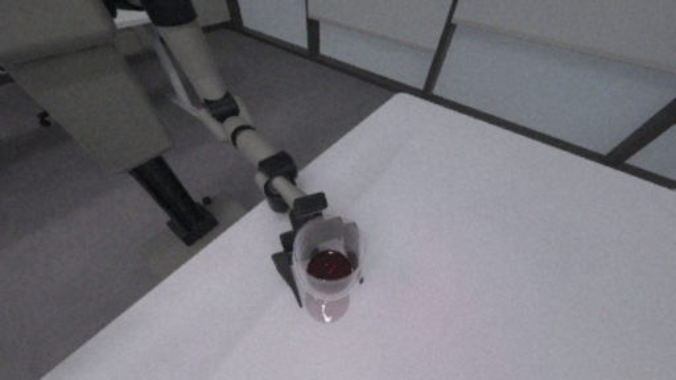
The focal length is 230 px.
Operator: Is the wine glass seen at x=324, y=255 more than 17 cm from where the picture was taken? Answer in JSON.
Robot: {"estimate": true}
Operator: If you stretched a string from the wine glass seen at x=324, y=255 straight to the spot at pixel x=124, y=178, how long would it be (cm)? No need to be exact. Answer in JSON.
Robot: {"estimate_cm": 187}
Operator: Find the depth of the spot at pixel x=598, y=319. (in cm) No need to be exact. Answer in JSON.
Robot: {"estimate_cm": 38}
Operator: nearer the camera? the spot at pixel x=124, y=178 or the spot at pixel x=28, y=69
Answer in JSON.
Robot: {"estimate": "spot at pixel x=28, y=69"}
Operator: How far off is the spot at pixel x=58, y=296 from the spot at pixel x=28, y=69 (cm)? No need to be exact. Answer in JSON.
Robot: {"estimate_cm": 122}
